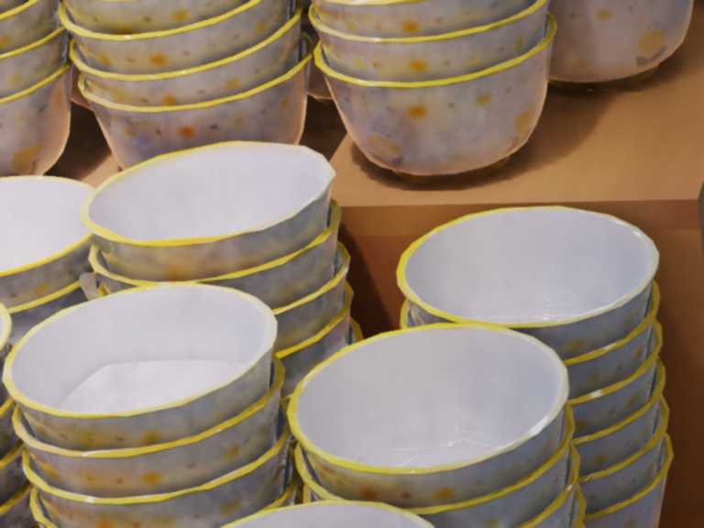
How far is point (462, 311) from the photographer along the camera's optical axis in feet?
4.328

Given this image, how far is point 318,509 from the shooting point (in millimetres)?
1141

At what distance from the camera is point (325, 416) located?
1203mm

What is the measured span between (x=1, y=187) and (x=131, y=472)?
276 millimetres

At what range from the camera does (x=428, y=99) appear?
51.75 inches

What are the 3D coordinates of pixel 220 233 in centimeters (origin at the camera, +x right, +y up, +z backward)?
(-6.4, 1.5, -135.2)

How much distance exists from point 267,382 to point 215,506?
59 mm

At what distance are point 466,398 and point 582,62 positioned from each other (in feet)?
0.849

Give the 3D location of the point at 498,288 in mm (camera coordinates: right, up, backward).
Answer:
(70, -12, -1327)

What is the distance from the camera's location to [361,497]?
1144mm

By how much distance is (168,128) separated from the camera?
4.452 ft

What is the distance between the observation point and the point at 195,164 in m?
1.347

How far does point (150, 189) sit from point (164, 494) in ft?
0.733

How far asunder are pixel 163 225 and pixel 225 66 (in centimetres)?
8.3

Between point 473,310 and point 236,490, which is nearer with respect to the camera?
point 236,490

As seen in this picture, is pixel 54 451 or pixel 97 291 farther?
pixel 97 291

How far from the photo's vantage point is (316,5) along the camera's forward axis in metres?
1.333

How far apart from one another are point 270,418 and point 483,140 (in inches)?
8.43

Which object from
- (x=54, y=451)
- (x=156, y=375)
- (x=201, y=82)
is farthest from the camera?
(x=201, y=82)

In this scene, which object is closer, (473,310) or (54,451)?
(54,451)

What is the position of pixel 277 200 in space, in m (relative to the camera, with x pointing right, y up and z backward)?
(-0.036, 0.031, -1.340)

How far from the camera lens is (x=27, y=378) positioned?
3.978ft

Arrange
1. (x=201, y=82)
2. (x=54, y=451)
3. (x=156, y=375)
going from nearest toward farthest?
(x=54, y=451), (x=156, y=375), (x=201, y=82)
